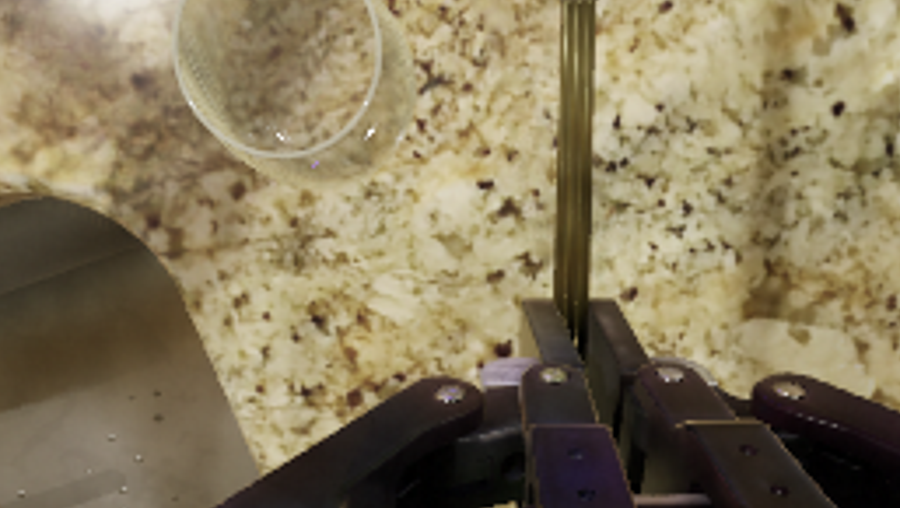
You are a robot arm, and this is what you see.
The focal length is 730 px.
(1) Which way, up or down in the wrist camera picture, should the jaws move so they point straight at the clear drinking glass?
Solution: up
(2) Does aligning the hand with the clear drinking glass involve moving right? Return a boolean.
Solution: false
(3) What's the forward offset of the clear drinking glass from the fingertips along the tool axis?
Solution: 0.198 meters
